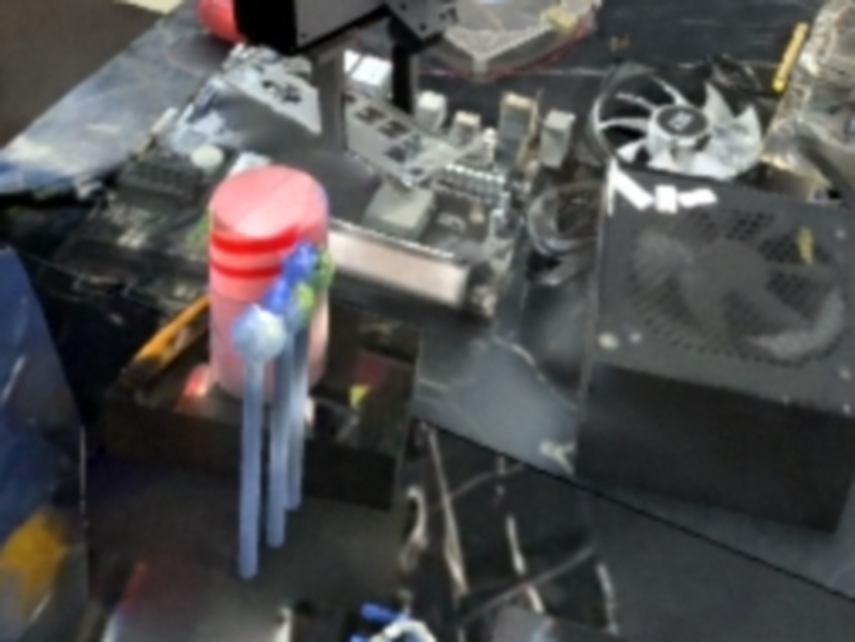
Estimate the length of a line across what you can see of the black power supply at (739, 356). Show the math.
Real span ≈ 17.9 cm
Opposite edges: (707, 506), (776, 193)
Apparent span = √((776 - 707)² + (506 - 193)²) = 321 px
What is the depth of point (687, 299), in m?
0.848
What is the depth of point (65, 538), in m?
0.737
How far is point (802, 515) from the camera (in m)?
0.846
